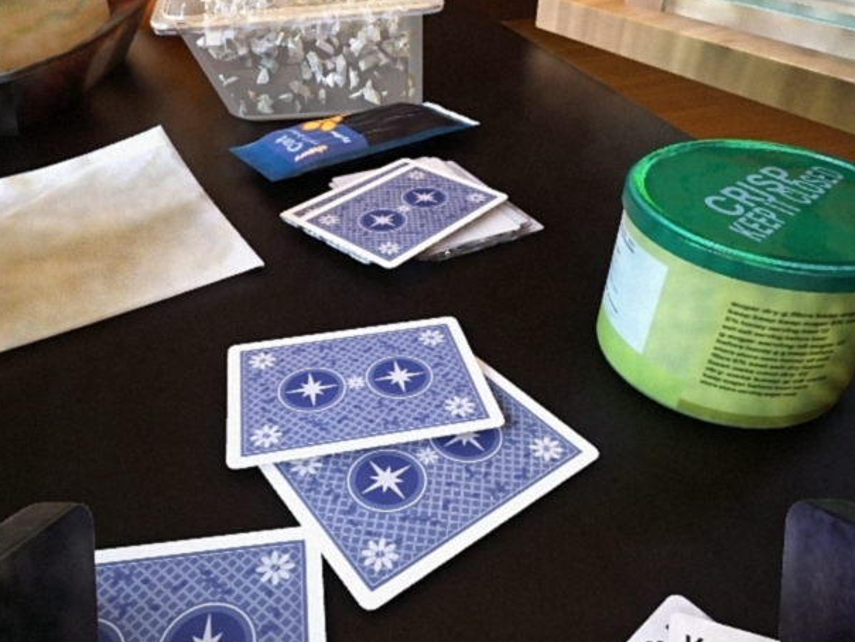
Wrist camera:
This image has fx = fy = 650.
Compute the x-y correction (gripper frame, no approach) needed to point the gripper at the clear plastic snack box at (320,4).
4.7 centimetres left, then 20.3 centimetres up.
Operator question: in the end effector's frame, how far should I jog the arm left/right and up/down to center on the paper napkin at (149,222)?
12.2 centimetres left, then 6.3 centimetres up.
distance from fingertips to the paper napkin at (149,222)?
Approximately 26.6 centimetres.
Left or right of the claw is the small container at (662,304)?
Right.
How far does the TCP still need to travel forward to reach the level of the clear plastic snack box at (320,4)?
Approximately 32.5 centimetres.
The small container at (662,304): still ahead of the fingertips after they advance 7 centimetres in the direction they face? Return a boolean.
True
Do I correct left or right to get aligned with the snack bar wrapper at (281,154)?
Left.
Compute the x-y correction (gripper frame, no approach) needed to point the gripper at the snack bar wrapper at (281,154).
6.4 centimetres left, then 10.4 centimetres up.
